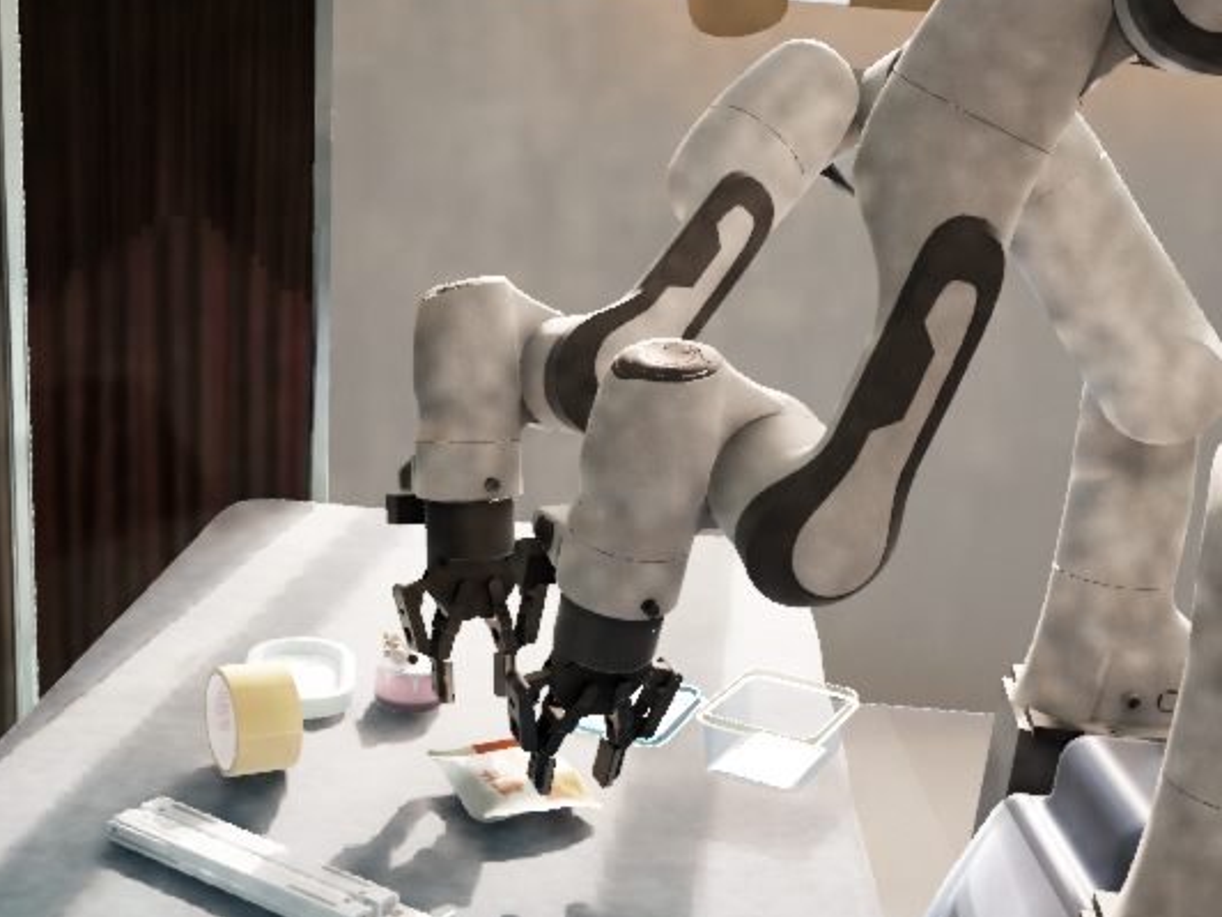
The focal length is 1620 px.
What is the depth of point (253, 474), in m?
2.109
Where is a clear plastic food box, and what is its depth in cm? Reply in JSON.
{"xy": [745, 729], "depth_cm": 134.1}
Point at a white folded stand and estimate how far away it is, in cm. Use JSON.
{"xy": [223, 853], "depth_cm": 115.0}
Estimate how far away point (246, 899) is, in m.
1.125
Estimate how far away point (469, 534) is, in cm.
131.6
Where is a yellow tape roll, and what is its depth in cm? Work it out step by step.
Pixel: (269, 702)
Edges: (246, 664), (260, 771)
Size in pixels = √((260 − 246)² + (771 − 664)²) = 108 px
Actual size ≈ 8.7 cm
Depth = focal length × actual size ÷ size in pixels = 1620 × 8.7 ÷ 108 = 130.5 cm
